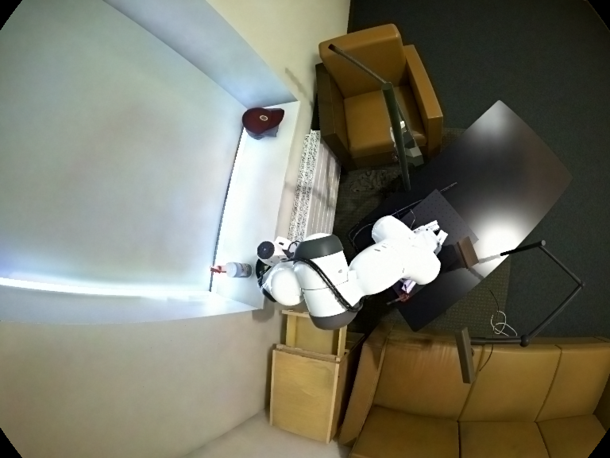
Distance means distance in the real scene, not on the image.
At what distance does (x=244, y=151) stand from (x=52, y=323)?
4.795ft

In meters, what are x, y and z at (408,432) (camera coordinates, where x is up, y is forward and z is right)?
(-1.131, 0.983, 0.575)

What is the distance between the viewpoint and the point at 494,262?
91.2cm

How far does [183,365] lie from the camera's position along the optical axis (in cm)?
85.1

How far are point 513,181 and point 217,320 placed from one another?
5.121 ft

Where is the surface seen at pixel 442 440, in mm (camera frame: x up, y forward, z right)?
(-1152, 870, 746)

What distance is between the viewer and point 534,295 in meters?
1.270

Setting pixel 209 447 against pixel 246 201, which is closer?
pixel 209 447

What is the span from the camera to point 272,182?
1.451 meters

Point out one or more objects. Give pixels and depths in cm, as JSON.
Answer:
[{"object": "wooden panel", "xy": [285, 348], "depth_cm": 132.2}, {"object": "spray bottle", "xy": [241, 268], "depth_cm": 131.3}, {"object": "dark red cap", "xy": [260, 124], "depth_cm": 145.6}]

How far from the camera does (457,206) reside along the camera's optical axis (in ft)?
3.379

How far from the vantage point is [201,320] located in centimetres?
95.1

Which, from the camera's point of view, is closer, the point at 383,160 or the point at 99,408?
the point at 99,408

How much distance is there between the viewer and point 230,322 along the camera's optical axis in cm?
112.1

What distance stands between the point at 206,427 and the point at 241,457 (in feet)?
0.814

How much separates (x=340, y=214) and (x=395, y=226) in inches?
53.68

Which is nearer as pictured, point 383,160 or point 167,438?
point 167,438

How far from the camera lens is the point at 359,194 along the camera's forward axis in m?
2.029
